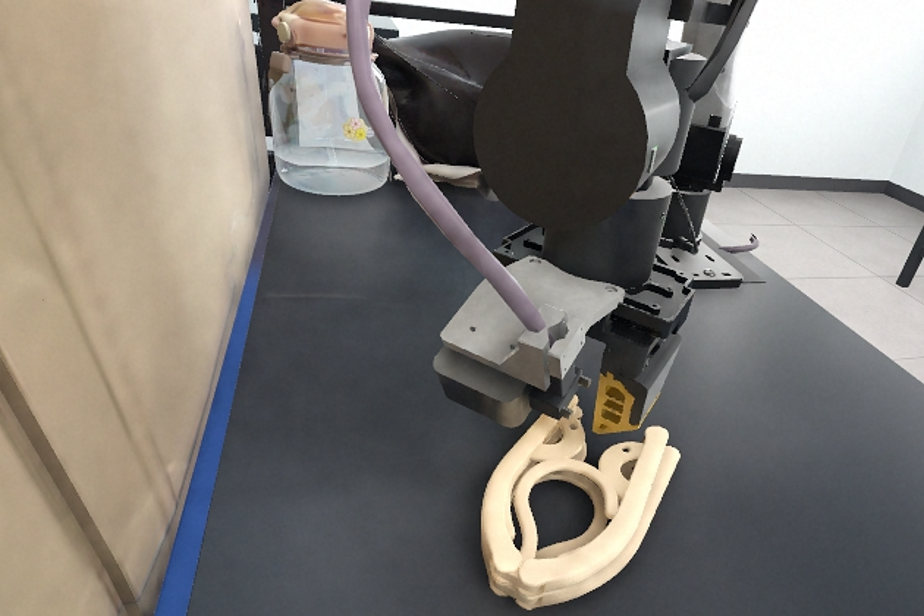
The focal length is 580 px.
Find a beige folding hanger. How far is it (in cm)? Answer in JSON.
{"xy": [541, 578], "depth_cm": 24.3}
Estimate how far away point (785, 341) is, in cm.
48.7
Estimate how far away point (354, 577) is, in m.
0.25
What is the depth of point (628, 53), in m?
0.16
